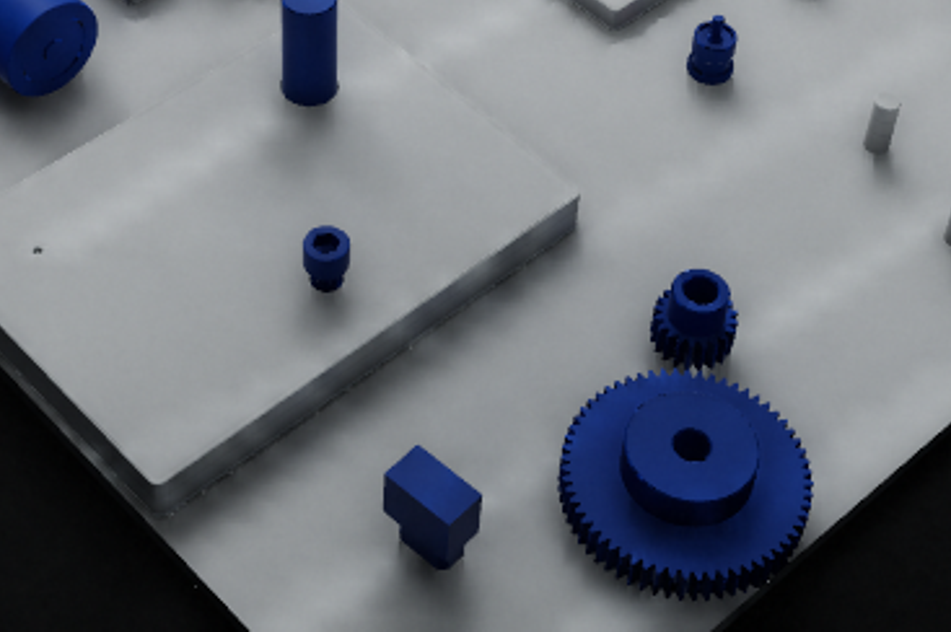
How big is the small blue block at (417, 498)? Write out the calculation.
Actual size ≈ 2.6 cm
Edges: (386, 473), (468, 539)
Size in the image = √((468 - 386)² + (539 - 473)²) = 105 px
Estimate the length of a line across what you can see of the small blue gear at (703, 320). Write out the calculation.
Actual size ≈ 2.2 cm
Edges: (653, 311), (735, 327)
Size in the image = √((735 - 653)² + (327 - 311)²) = 84 px
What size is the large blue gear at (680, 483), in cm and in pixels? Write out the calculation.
Actual size ≈ 6.2 cm
Edges: (562, 454), (808, 515)
Size in the image = √((808 - 562)² + (515 - 454)²) = 253 px
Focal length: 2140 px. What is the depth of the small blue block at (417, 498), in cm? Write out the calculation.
Depth = focal length · actual size / size in the image = 2140 · 2.6 / 105 = 53.0 cm
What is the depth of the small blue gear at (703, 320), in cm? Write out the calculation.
Depth = focal length · actual size / size in the image = 2140 · 2.2 / 84 = 56.0 cm
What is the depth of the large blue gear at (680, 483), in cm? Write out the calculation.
Depth = focal length · actual size / size in the image = 2140 · 6.2 / 253 = 52.4 cm
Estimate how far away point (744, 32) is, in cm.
66.4
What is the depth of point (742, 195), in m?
0.615
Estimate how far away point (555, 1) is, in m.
0.672
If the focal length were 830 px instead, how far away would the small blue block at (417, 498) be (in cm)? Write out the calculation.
Depth = focal length · actual size / size in the image = 830 · 2.6 / 105 = 20.6 cm
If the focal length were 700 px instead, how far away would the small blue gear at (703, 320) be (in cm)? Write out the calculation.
Depth = focal length · actual size / size in the image = 700 · 2.2 / 84 = 18.3 cm
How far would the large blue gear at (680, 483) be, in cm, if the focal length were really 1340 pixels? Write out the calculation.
Depth = focal length · actual size / size in the image = 1340 · 6.2 / 253 = 32.8 cm
